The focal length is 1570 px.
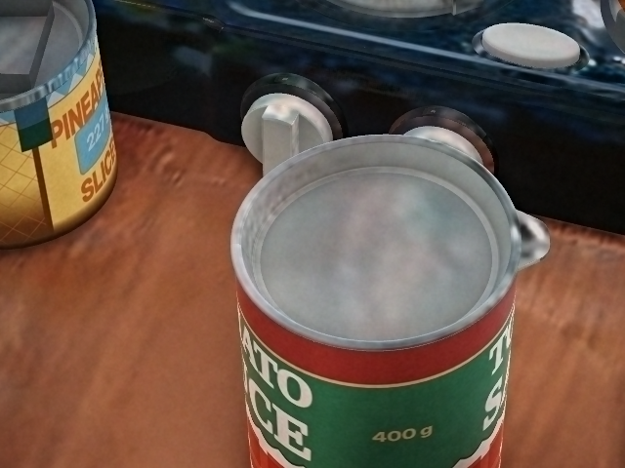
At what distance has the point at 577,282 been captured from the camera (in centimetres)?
46.9

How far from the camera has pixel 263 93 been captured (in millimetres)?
489

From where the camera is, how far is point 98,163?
19.04 inches

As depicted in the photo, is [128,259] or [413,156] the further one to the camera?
[128,259]

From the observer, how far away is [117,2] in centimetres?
50.1

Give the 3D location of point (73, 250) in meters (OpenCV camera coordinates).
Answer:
(-0.073, 0.005, 0.483)

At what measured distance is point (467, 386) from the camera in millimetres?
364

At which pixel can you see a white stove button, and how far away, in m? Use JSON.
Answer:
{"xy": [503, 40], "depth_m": 0.480}

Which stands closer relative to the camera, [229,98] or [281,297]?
[281,297]

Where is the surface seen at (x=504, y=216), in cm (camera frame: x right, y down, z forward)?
(4.5, -0.4, 37.0)

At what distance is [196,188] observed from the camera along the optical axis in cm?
50.1

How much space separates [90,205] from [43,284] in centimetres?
3.1

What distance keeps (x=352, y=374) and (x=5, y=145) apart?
15.2 centimetres

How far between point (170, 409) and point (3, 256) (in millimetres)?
82

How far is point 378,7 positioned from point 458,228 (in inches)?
5.32

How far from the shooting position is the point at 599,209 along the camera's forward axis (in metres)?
0.477

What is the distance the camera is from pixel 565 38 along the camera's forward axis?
48.0 centimetres
